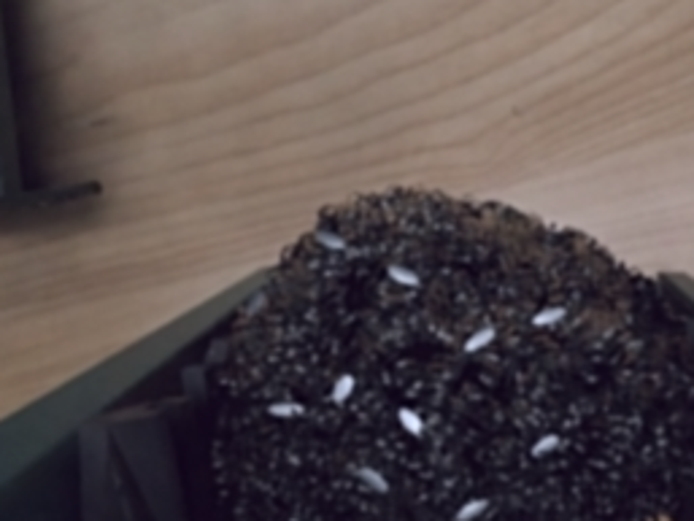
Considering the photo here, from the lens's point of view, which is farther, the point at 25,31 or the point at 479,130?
the point at 25,31

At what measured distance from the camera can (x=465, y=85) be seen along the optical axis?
18.3cm

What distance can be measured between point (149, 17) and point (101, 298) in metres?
0.108

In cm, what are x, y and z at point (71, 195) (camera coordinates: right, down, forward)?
(-8.6, -2.0, 21.4)

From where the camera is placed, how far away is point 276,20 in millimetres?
196

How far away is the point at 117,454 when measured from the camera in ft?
0.144

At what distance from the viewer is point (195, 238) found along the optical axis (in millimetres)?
227

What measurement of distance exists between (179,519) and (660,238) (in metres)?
0.186

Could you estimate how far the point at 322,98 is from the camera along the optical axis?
199 mm

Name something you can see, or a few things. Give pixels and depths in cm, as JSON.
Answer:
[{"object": "dark bristly scourer", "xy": [465, 506], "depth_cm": 3.9}]

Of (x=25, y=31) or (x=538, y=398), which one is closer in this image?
(x=538, y=398)

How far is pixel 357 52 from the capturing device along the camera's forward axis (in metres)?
0.191

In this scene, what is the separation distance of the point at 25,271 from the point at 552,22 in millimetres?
222

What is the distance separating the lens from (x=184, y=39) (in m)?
0.207

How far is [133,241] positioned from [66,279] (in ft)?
0.113

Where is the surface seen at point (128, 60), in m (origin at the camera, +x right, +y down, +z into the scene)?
(-0.067, -0.066, 0.215)

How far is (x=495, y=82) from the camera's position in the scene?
18.0 cm

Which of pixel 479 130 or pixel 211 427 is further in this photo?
pixel 479 130
